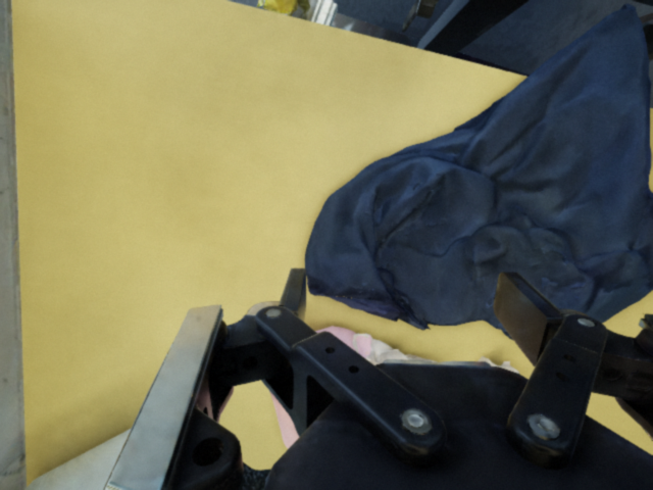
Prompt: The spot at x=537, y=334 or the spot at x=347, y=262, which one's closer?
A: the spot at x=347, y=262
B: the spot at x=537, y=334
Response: B

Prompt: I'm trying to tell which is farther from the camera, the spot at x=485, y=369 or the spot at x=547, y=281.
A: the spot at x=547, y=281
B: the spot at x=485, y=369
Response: A

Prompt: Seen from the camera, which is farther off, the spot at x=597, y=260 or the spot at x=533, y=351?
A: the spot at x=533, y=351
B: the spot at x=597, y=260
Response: B

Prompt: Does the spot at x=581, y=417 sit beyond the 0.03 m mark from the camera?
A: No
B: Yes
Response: B

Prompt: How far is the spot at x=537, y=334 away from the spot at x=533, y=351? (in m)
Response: 0.007 m

